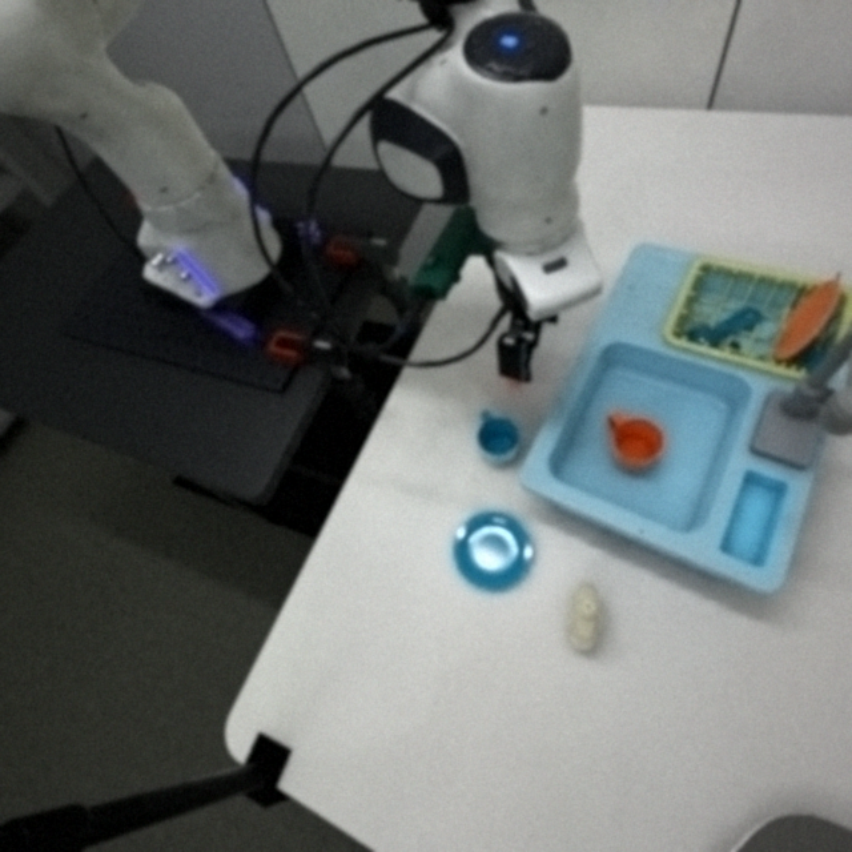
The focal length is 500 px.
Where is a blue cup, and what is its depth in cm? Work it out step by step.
Position in the image: (501, 450)
Edge pixels: (478, 429), (516, 447)
Size in the image = sqrt((516 - 478)**2 + (447 - 429)**2) = 42 px
True size ~ 5.7 cm
Depth = focal length * true size / size in the image = 500 * 5.7 / 42 = 67.9 cm
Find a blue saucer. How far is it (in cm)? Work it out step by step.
Position in the image: (493, 555)
Edge pixels: (452, 550), (531, 550)
Size in the image = 531 - 452 = 79 px
True size ~ 9.7 cm
Depth = focal length * true size / size in the image = 500 * 9.7 / 79 = 61.4 cm
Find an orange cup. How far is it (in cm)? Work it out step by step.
Position in the image: (637, 443)
Edge pixels: (633, 418), (644, 467)
Size in the image = sqrt((644 - 633)**2 + (467 - 418)**2) = 50 px
True size ~ 5.9 cm
Depth = focal length * true size / size in the image = 500 * 5.9 / 50 = 59.0 cm
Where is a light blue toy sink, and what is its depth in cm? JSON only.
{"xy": [747, 491], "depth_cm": 54.6}
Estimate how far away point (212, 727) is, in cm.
122.2
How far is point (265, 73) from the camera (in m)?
1.232
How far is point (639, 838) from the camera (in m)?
0.481
